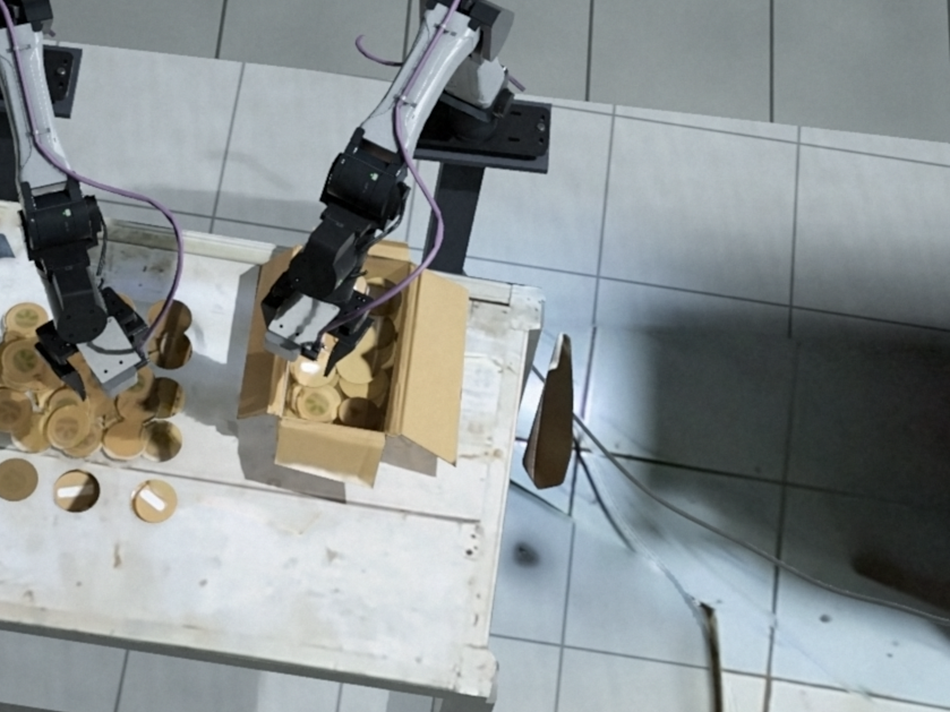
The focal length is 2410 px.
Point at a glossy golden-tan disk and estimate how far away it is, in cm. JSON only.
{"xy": [151, 500], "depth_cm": 283.3}
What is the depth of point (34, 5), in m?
2.66
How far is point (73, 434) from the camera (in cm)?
285.9
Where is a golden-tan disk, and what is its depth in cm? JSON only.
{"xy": [26, 360], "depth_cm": 290.4}
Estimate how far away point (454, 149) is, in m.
3.11
